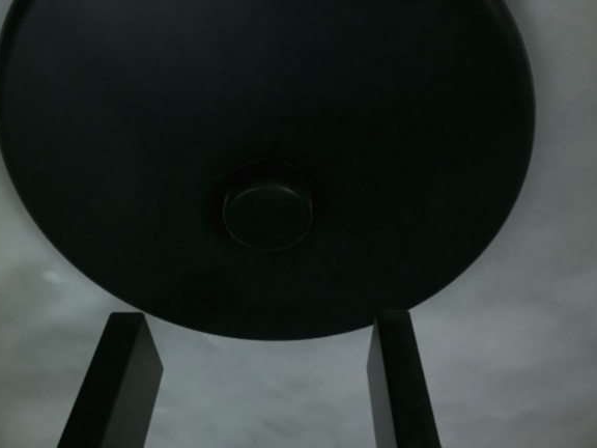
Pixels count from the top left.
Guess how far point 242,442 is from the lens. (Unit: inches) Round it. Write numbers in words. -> Twelve inches
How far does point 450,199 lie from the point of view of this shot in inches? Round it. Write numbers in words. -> Six inches
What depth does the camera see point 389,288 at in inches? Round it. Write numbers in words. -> Seven inches
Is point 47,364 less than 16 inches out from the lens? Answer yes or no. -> Yes
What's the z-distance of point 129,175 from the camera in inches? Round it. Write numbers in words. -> Five inches
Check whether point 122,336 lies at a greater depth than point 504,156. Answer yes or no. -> No
